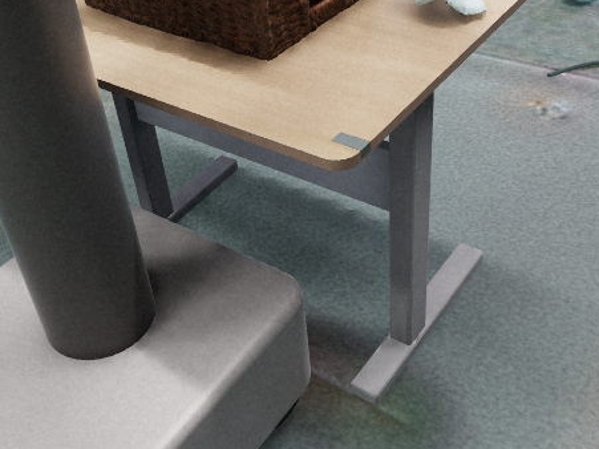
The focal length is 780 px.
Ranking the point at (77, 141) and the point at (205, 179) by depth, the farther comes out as the point at (205, 179).
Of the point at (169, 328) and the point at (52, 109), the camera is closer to the point at (52, 109).
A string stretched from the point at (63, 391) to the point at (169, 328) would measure 17.3 centimetres.
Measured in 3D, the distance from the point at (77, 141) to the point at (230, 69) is 22.4 centimetres.
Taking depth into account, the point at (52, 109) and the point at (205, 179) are 91.7 centimetres apart.
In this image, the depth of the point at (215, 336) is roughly 111.0 centimetres.
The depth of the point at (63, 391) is 105.0 centimetres.
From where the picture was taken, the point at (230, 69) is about 98.1 centimetres away.
